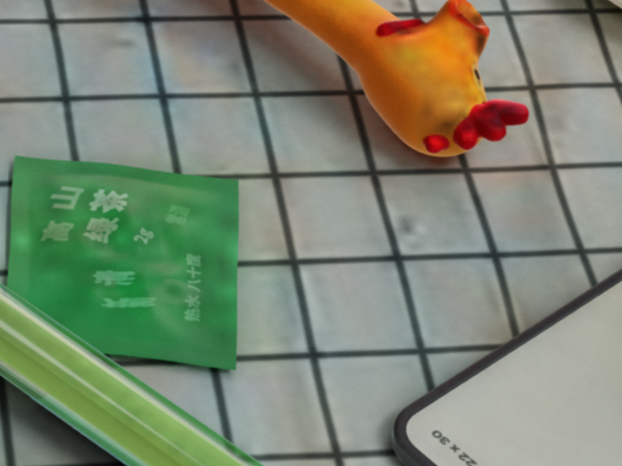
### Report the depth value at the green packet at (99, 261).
About 970 millimeters.

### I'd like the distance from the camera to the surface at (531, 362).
About 958 millimeters.

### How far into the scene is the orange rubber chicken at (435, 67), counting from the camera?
About 1018 millimeters.

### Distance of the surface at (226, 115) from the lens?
About 1044 millimeters.

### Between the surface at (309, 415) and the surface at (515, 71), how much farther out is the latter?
About 148 millimeters.

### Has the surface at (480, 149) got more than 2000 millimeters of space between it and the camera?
No.

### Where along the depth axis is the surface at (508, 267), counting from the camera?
About 1001 millimeters.

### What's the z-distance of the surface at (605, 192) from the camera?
About 1038 millimeters.

